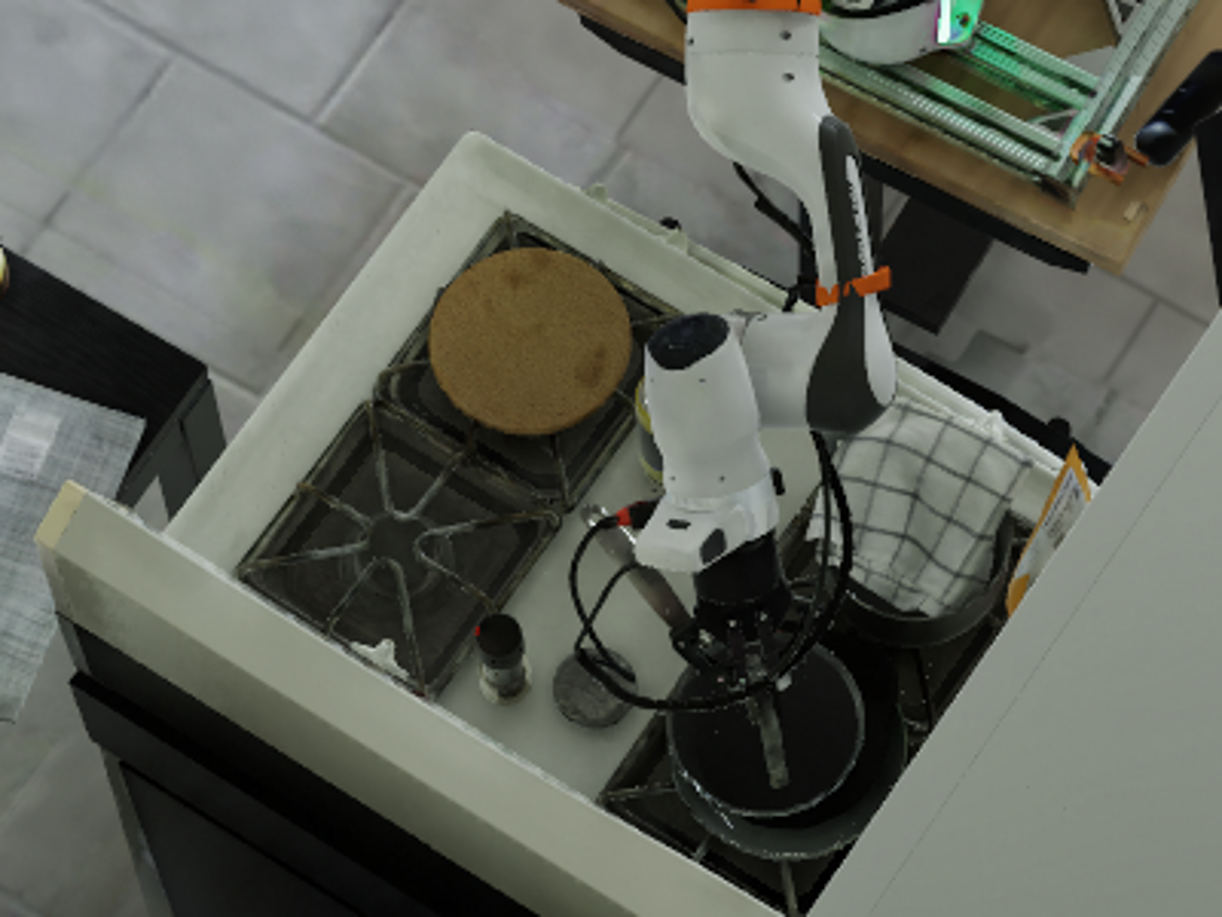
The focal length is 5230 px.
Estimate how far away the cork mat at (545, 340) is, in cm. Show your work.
Real span ≈ 18.3 cm
Opposite edges: (427, 340), (632, 340)
Span in pixels = 632 - 427 = 205 px
Depth = focal length · real span / span in pixels = 5230 · 18.3 / 205 = 466.9 cm
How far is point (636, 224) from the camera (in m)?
4.901
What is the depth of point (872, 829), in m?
3.879
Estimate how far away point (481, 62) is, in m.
5.843
